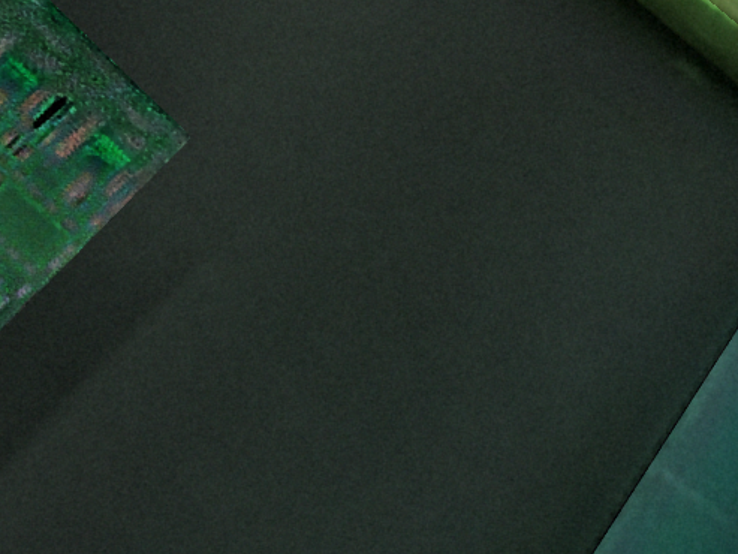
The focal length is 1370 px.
Query: Find the distance between point (x=583, y=445) and the camera. (in cm) Round it. Answer in JSON.
Result: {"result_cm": 60}
Query: What's the depth to point (x=506, y=520) in cm? Round it. Answer in JSON.
Result: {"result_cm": 58}
Query: What's the camera depth reading for point (x=210, y=406) in cm? Round it. Answer in JSON.
Result: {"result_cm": 56}
Query: How far from the camera would you say point (x=86, y=393) is in cm? Round it. Answer in JSON.
Result: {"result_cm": 54}
Query: Distance from point (x=511, y=533) to point (x=660, y=496) in cm? Round it. Answer in JSON.
Result: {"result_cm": 7}
Query: Distance of point (x=660, y=496) from the lens in cm? Round it. Answer in JSON.
Result: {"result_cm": 59}
Query: What's the z-distance of point (x=162, y=548) from the camera in cm? Round it. Answer in JSON.
Result: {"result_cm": 53}
